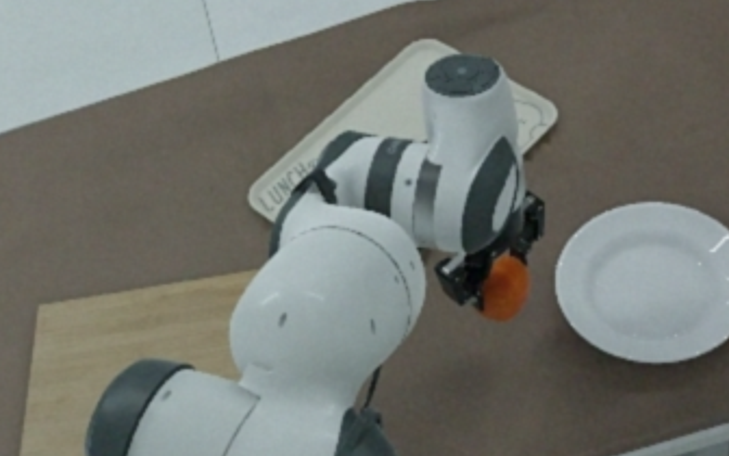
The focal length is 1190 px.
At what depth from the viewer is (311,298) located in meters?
0.77

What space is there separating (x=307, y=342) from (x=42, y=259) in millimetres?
976

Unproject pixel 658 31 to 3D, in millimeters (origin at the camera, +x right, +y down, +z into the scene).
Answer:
(412, -276, 1692)

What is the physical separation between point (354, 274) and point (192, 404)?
0.457 feet

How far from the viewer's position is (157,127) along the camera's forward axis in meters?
1.76

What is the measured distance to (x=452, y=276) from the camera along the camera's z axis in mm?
1253

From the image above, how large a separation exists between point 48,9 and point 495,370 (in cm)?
102.9

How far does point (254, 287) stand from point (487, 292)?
573 millimetres

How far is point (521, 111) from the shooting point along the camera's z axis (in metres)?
1.65

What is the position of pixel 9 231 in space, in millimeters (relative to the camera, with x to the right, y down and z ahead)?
(-512, 5, 1690)

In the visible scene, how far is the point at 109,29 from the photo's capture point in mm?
1913

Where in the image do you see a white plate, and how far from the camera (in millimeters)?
(632, 300), 1436 millimeters

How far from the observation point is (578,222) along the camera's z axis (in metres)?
1.52

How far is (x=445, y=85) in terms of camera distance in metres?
1.07

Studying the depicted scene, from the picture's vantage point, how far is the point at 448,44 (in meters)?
1.75
